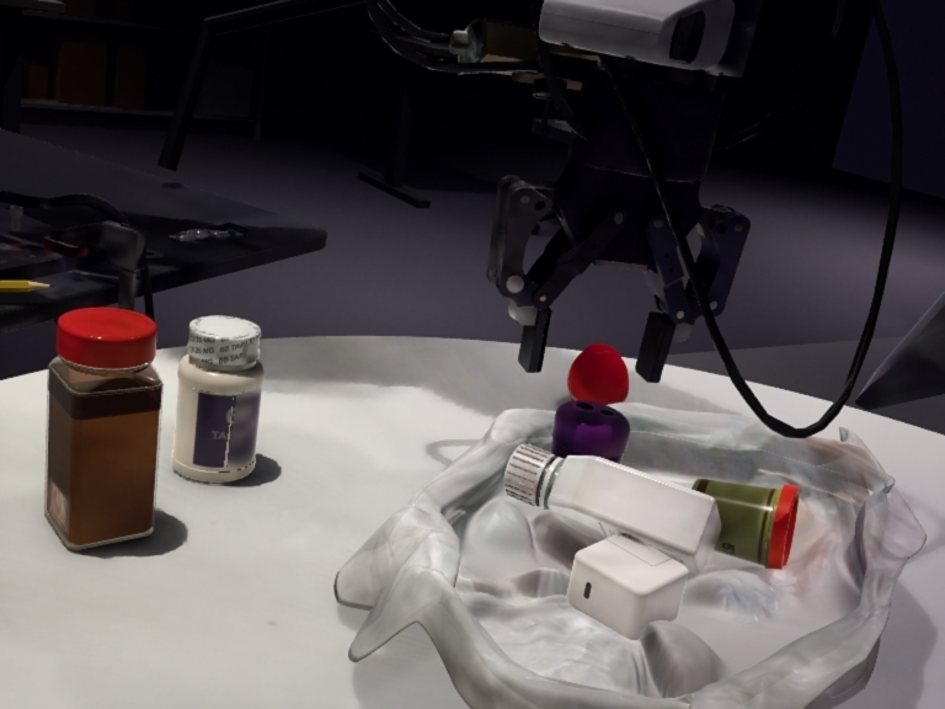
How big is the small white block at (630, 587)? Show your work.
Physical size ≈ 6.0 cm
Opposite edges: (574, 555), (677, 614)
Size in the image = sqrt((677 - 574)^2 + (614 - 555)^2) = 119 px
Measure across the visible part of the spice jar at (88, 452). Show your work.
Physical size ≈ 5.4 cm
Opposite edges: (45, 451), (158, 454)
Size in the image = sqrt((158 - 45)^2 + (454 - 451)^2) = 113 px
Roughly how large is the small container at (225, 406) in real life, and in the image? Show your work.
Physical size ≈ 6.7 cm
Opposite edges: (212, 482), (221, 365)
Size in the image = sqrt((221 - 212)^2 + (482 - 365)^2) = 117 px
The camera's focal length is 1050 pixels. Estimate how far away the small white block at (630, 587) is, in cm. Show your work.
Distance from the camera = focal length * physical size / size in the image = 1050 * 6.0 / 119 = 52.9 cm
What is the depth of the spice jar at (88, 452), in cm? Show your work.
Distance from the camera = focal length * physical size / size in the image = 1050 * 5.4 / 113 = 50.2 cm
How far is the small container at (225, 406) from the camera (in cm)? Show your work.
Distance from the camera = focal length * physical size / size in the image = 1050 * 6.7 / 117 = 60.1 cm
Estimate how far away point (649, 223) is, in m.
0.558
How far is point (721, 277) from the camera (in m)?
0.586
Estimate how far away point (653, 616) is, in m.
0.498
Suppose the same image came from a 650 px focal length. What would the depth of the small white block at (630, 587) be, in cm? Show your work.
Distance from the camera = focal length * physical size / size in the image = 650 * 6.0 / 119 = 32.8 cm
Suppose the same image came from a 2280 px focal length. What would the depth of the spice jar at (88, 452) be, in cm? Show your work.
Distance from the camera = focal length * physical size / size in the image = 2280 * 5.4 / 113 = 109.0 cm
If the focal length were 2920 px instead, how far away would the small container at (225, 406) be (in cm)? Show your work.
Distance from the camera = focal length * physical size / size in the image = 2920 * 6.7 / 117 = 167.2 cm
